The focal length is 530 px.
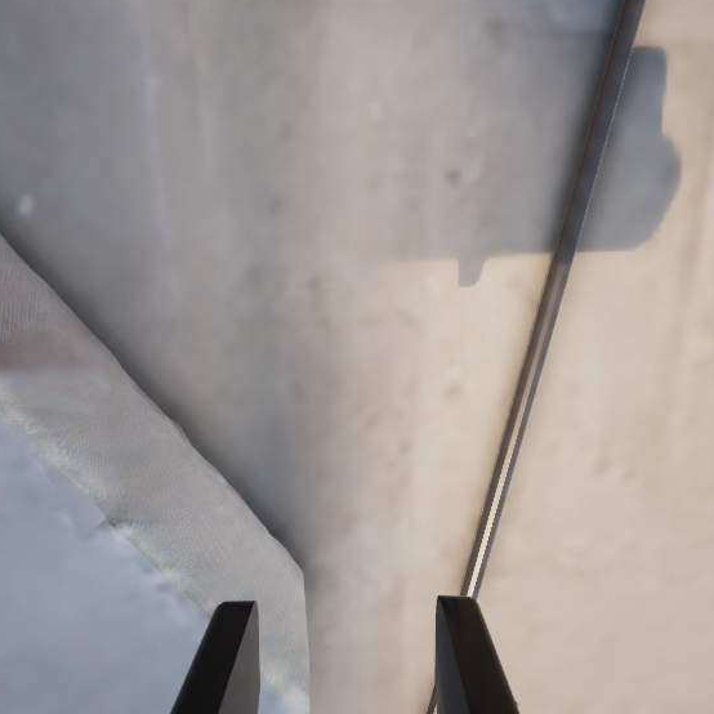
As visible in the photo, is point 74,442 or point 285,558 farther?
point 285,558

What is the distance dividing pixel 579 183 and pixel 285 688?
187 mm

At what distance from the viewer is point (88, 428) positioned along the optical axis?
14.4cm

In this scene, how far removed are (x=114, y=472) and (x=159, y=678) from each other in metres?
0.05

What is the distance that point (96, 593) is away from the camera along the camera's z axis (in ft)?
0.43

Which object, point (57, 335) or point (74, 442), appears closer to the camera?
point (74, 442)

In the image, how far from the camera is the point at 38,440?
12.5 centimetres

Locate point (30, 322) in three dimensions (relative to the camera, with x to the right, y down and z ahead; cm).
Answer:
(-9.5, -1.0, 15.3)

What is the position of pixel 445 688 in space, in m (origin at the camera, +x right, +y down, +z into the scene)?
(0.014, 0.052, 0.084)

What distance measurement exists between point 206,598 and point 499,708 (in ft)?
0.31

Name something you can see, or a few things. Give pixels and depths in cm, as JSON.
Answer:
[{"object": "long dark grey strand", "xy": [572, 236], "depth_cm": 18.9}]

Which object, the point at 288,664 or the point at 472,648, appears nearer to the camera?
the point at 472,648

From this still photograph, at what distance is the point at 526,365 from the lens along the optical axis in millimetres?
201

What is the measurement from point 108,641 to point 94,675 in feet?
0.04

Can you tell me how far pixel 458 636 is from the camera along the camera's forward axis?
0.08 metres

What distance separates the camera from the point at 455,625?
0.08m

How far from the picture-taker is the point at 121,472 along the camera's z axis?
14.4 cm

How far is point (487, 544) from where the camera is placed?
0.21 meters
